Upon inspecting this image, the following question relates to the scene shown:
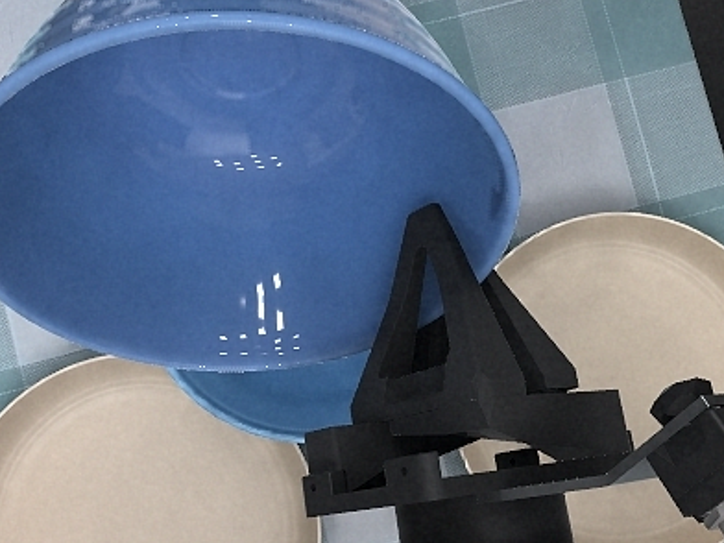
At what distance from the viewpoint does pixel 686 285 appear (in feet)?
1.768

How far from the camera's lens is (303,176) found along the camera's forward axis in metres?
0.361

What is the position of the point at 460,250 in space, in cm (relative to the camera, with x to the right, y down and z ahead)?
(3.4, -0.7, 31.3)

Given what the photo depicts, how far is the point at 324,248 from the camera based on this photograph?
35.8cm

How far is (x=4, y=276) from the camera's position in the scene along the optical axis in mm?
292

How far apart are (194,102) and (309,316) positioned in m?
0.092

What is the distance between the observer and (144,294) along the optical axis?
342 mm

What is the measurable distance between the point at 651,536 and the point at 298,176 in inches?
12.28

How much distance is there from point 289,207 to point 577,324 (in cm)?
23.8

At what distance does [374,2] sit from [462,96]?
0.037 m

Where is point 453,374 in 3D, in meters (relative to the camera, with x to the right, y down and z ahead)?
(0.029, 0.032, 0.285)

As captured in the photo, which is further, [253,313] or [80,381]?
[80,381]

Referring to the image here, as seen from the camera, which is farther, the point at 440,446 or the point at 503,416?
the point at 440,446

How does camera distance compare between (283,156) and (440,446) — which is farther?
(283,156)

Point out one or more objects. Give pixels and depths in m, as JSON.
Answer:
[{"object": "blue bowl", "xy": [115, 194], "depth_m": 0.339}]

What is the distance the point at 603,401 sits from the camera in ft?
1.015

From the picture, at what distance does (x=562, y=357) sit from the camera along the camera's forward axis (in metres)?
0.306

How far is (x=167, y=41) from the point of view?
31.7 centimetres
